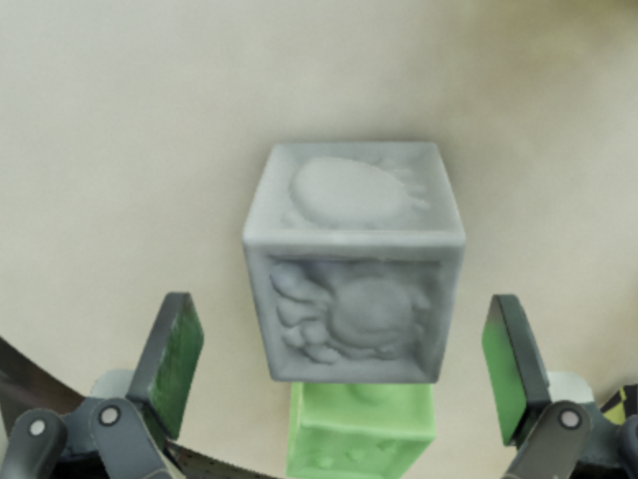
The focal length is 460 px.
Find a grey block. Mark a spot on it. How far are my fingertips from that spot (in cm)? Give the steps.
Where the fingertips would meet: at (342, 286), depth ≈ 14.0 cm
Grey block: at (318, 267), depth ≈ 11.7 cm
Forward = object depth - fingertip depth = 11.7 - 14.0 = -2.3 cm
Right of the fingertips ≈ -0.5 cm
Down from the fingertips ≈ -0.7 cm
Distance = √(forward² + right² + down²) = √((-2.3)² + (-0.5)² + (-0.7)²) = 2.5 cm
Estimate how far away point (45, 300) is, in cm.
19.9
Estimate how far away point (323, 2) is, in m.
0.122
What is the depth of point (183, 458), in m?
0.425
